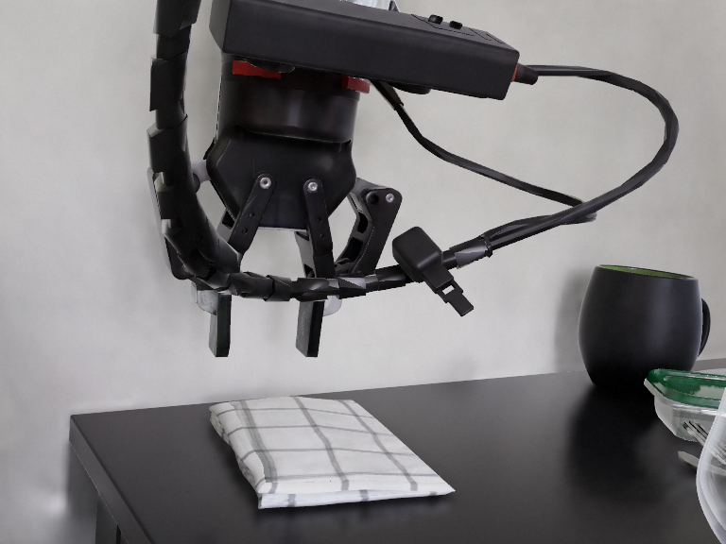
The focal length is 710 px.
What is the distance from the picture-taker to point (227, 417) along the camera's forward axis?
43.3 centimetres

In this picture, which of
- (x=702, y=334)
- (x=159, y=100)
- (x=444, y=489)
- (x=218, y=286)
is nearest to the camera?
(x=159, y=100)

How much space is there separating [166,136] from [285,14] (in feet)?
0.401

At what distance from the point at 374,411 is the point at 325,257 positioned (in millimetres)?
164

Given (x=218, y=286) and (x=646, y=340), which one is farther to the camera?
(x=646, y=340)

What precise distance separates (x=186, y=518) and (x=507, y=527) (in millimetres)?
154

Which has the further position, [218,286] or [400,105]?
[400,105]

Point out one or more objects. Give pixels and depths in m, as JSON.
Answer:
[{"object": "black green mug", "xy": [653, 314], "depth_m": 0.599}, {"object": "white checkered towel", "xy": [290, 472], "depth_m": 0.362}]

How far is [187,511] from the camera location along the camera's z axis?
0.335 metres

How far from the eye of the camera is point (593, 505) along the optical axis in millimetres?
385

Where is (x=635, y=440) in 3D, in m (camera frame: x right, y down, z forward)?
(0.193, 0.120, 0.505)

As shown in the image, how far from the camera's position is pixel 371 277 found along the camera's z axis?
11.21 inches

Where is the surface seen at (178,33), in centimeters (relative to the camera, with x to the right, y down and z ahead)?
(-4.1, -5.3, 15.9)

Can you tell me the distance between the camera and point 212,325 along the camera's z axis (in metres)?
0.398

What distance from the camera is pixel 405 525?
0.341 metres

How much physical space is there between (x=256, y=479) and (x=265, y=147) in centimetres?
17.0

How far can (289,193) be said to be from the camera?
0.384 metres

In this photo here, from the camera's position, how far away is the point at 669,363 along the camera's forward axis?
602mm
